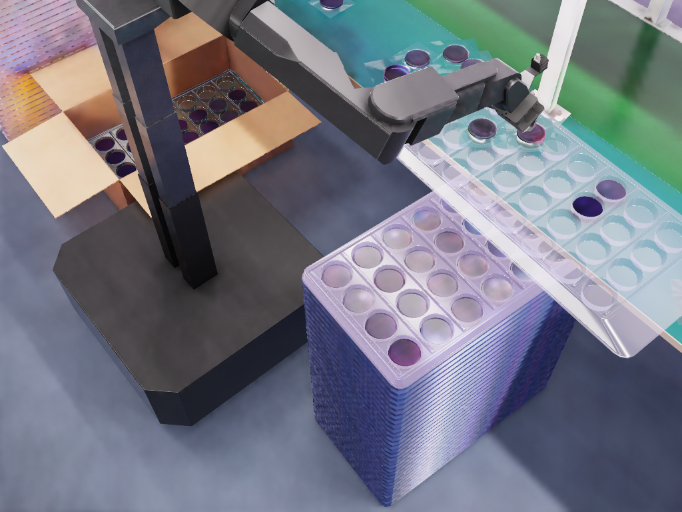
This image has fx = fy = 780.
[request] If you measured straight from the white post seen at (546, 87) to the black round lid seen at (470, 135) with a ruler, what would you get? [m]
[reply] 0.22
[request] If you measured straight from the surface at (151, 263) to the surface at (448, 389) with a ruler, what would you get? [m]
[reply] 0.97
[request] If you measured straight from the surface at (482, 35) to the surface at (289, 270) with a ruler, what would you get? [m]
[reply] 0.80
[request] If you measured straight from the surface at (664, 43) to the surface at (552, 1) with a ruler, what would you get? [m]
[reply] 0.30
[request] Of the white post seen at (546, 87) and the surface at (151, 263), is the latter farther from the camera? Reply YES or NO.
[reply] YES.
